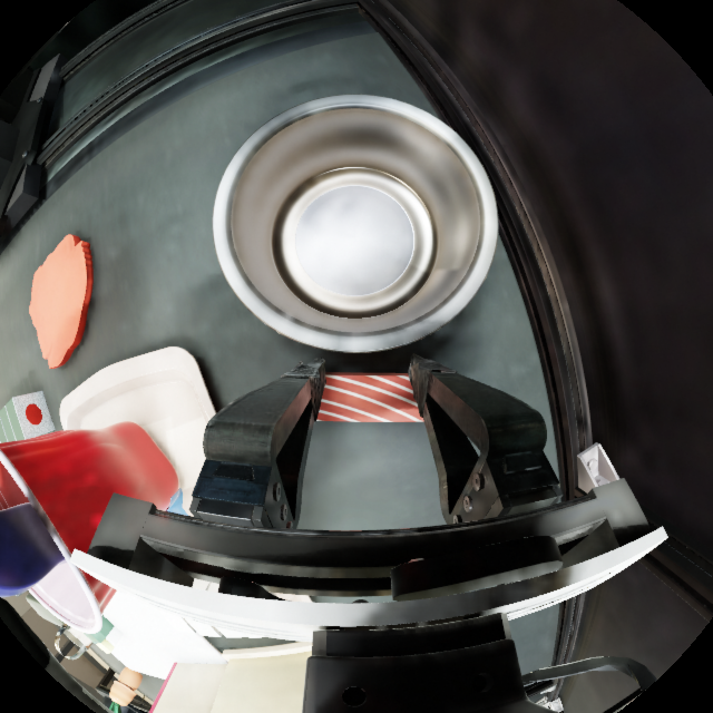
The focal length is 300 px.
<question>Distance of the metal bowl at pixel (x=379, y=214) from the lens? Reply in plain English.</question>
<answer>Roughly 15.8 centimetres.</answer>
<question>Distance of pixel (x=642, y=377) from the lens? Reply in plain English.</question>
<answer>Roughly 10.5 centimetres.</answer>
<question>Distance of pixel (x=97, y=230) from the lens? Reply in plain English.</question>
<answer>Roughly 15.4 centimetres.</answer>
